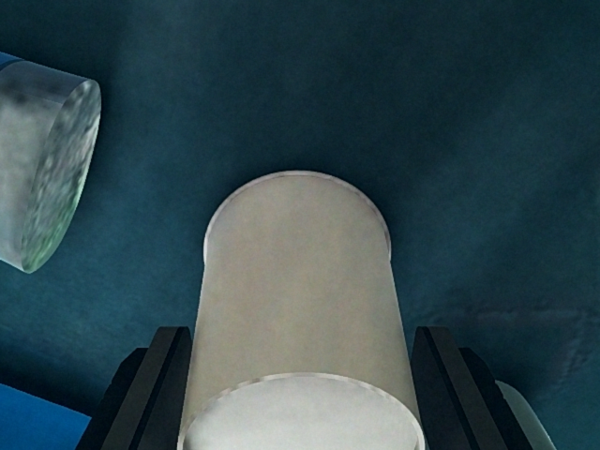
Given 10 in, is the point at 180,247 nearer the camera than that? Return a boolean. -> True
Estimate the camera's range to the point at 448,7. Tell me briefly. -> It's roughly 4.7 in from the lens.
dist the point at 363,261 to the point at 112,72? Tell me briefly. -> Approximately 3.8 in.
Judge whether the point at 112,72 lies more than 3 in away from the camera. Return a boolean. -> True
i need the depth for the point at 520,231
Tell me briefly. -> Maybe 6.1 in.
